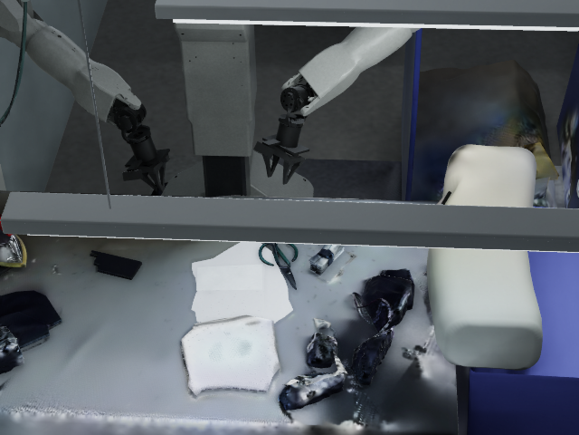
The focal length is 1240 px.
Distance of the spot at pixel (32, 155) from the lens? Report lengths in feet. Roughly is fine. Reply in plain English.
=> The distance from the camera to the spot at pixel (32, 155) comes out to 14 feet.
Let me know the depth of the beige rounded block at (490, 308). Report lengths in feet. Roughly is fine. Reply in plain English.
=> The beige rounded block at (490, 308) appears at a camera distance of 9 feet.
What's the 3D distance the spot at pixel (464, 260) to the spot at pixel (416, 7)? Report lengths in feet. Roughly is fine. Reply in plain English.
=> The distance of the spot at pixel (464, 260) from the spot at pixel (416, 7) is about 2 feet.
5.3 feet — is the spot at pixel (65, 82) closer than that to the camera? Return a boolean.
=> false
